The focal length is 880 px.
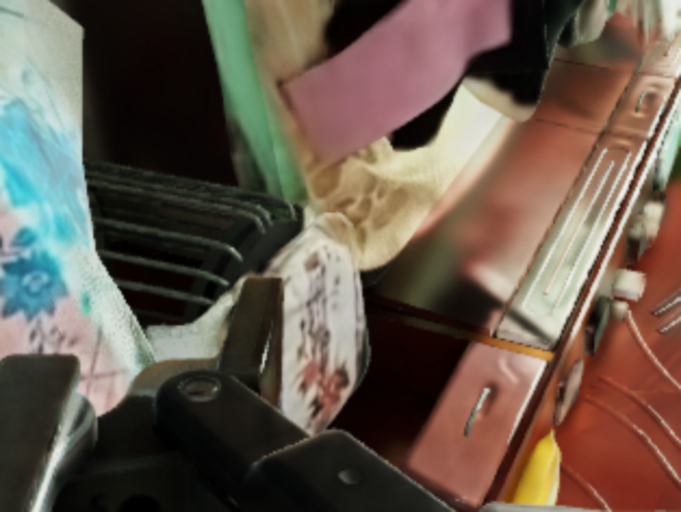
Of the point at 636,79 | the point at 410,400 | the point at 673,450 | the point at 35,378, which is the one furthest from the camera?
the point at 636,79

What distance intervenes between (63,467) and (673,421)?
4.147 ft

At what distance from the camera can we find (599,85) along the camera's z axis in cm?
177.6

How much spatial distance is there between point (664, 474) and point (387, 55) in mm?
663

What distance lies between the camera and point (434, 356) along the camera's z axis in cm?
127.5

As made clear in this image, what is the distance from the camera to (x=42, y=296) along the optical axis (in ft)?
1.17

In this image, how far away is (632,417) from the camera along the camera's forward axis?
49.41 inches

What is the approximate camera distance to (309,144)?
110.4 cm

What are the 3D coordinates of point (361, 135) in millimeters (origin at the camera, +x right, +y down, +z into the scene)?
(26, -150, 1097)

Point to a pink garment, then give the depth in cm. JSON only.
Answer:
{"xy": [361, 105], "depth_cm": 107.0}

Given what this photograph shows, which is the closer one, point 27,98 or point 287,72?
point 27,98

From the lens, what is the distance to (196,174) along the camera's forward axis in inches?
51.38

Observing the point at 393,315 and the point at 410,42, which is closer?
the point at 410,42

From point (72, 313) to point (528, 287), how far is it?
0.99 meters

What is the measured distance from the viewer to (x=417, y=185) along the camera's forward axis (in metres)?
1.38

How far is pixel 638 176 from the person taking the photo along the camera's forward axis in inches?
58.80

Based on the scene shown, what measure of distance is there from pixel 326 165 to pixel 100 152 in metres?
0.44

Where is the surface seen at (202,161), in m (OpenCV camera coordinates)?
(-0.200, -0.137, 1.283)

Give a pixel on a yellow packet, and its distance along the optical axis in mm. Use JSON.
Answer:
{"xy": [547, 454], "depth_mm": 1070}
